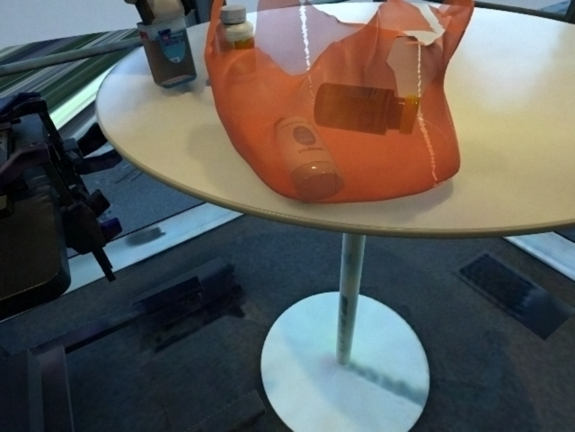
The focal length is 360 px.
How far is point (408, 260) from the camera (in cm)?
166.5
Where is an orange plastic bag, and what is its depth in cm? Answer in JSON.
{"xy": [329, 156], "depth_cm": 28.3}
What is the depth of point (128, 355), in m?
1.39
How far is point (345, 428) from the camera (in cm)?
114.3
